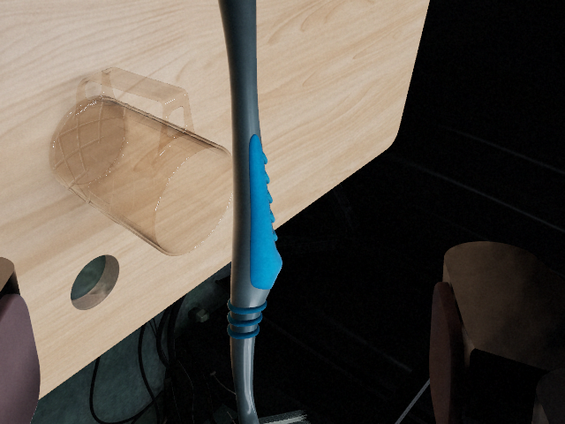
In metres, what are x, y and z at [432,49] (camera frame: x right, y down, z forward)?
(0.393, -0.428, 1.763)

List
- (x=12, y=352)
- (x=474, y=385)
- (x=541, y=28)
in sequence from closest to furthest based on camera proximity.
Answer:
(x=474, y=385) → (x=12, y=352) → (x=541, y=28)

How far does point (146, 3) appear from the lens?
17.91 inches

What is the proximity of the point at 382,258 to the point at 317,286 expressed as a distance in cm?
36.7

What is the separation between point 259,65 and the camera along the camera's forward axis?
1.958 ft

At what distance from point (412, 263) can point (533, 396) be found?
5.542 feet

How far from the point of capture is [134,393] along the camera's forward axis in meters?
1.94

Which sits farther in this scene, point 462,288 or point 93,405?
point 93,405

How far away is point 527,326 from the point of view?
12.5 cm

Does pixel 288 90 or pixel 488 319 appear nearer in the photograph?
pixel 488 319

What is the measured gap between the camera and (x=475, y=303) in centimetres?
13.3

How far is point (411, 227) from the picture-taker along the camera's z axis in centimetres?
203.7

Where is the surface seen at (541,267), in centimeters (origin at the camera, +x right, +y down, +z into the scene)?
(5.6, 1.2, 14.6)

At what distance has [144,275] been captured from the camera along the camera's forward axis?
0.59 m

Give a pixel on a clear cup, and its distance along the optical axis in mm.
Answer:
[107, 167], 410 mm

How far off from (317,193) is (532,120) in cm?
111.2

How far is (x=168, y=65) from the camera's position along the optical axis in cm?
49.9

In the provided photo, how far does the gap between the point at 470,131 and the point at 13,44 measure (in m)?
1.54
